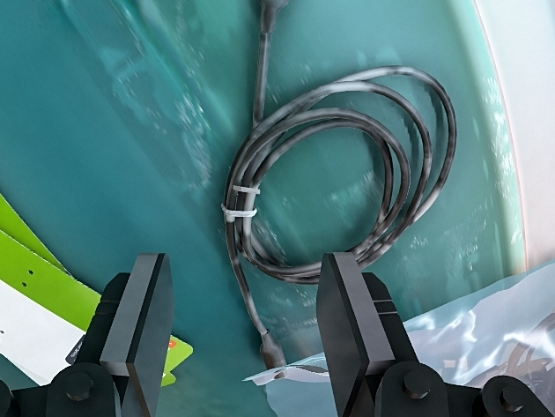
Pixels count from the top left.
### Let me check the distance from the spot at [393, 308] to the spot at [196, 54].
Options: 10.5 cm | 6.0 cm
10.5 cm

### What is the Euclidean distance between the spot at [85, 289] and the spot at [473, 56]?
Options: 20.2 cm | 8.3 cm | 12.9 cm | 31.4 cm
20.2 cm

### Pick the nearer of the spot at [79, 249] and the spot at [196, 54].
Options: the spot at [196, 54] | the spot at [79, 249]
the spot at [196, 54]

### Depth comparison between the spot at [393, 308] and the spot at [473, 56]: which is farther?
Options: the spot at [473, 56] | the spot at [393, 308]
the spot at [473, 56]

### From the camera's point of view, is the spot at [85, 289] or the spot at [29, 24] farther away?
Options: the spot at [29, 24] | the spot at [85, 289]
the spot at [85, 289]

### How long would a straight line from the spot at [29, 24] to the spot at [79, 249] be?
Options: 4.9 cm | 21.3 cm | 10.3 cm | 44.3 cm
10.3 cm

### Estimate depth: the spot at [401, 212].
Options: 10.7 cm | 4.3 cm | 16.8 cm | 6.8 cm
16.8 cm

